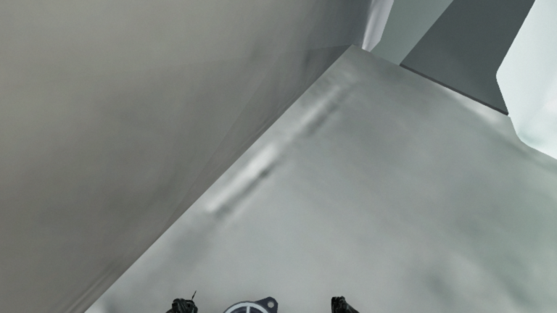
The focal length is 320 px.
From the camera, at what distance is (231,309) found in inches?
3.78

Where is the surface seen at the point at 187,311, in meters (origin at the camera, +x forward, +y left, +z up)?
(0.081, 0.023, -0.039)

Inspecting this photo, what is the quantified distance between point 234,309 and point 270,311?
0.011 m

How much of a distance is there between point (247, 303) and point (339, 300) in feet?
0.095

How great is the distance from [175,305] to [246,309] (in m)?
0.026

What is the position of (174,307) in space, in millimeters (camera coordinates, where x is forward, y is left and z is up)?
(77, 25, -36)

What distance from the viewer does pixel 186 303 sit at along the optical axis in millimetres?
82

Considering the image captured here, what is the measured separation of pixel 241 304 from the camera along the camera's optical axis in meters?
0.097

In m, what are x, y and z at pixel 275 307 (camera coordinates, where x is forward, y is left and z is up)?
(0.100, 0.001, -0.047)

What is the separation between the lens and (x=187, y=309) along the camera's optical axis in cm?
8.1

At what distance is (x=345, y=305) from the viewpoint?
80mm

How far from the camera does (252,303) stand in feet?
0.318

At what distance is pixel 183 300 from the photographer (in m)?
0.081

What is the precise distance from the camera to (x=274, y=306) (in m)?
0.100

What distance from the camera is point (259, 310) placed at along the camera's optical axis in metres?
0.096
